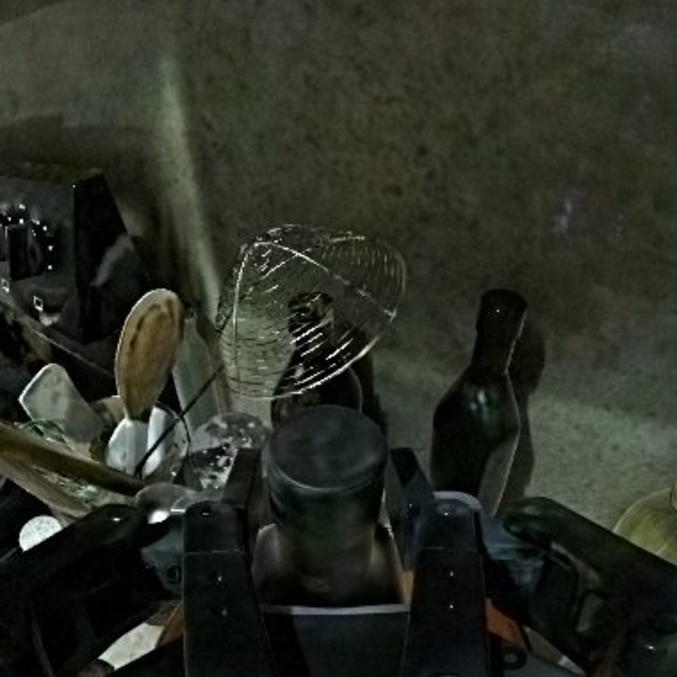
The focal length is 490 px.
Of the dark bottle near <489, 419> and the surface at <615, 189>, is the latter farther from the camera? Nope.
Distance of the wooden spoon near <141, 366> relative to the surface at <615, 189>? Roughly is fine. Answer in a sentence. The Euclidean distance from the surface at <615, 189> to the wooden spoon near <141, 366> measures 0.33 m.
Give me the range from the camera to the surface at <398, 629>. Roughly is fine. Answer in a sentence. The z-distance from the camera to the surface at <398, 629> is 0.07 m.
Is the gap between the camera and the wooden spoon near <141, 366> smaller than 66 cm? Yep.
